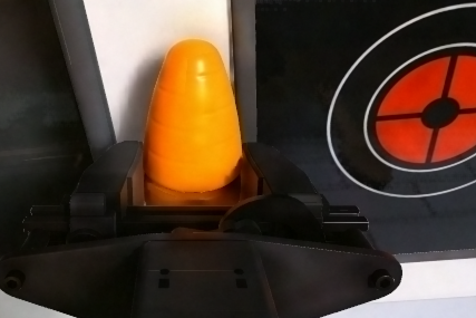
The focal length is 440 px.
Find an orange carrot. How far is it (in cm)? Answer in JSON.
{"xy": [185, 109], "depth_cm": 13.8}
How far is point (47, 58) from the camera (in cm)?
23.7
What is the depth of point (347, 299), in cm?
11.0
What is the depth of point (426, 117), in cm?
17.8
